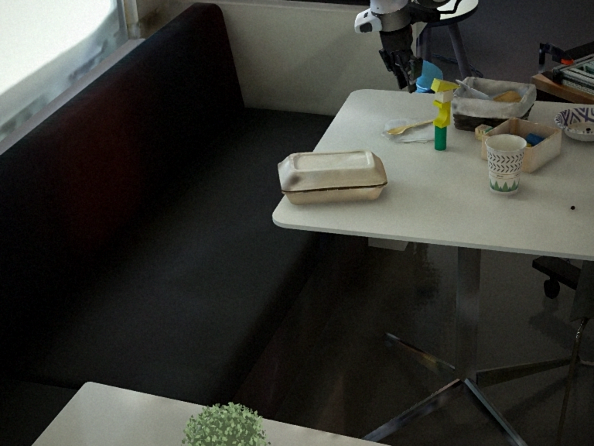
the yellow arch block at (445,114) range from camera: 8.7 feet
d(the yellow arch block at (445,114), pixel (480,221)): 1.2 feet
d(pixel (237,93), the beige takeout container at (336,169)): 4.0 feet
